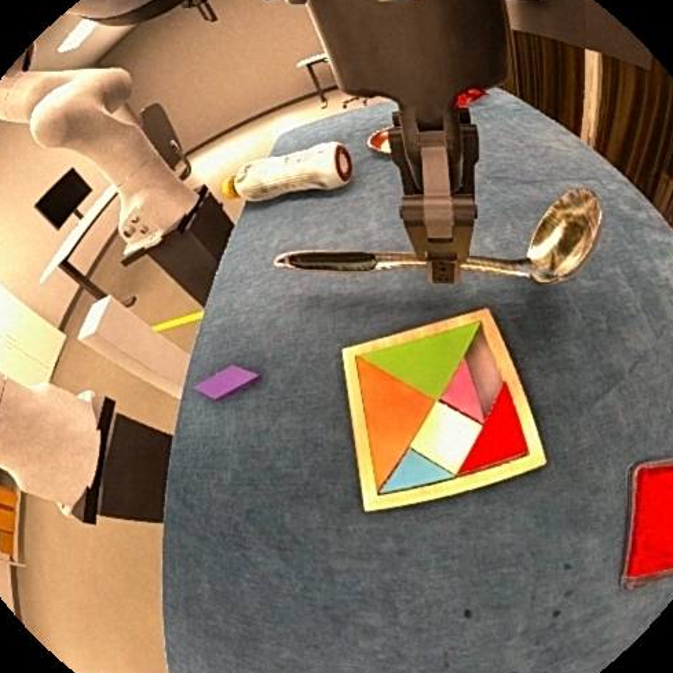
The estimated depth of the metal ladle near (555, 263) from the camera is 15.6 cm.
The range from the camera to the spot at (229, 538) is 17.7 cm.
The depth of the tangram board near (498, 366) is 17.7 cm.
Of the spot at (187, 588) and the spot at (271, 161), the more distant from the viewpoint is the spot at (271, 161).
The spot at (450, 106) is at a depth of 7.1 cm.
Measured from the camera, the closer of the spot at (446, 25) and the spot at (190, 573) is the spot at (446, 25).
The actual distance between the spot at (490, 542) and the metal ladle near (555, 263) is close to 18.4 cm.
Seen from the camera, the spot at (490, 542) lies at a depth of 12.7 cm.
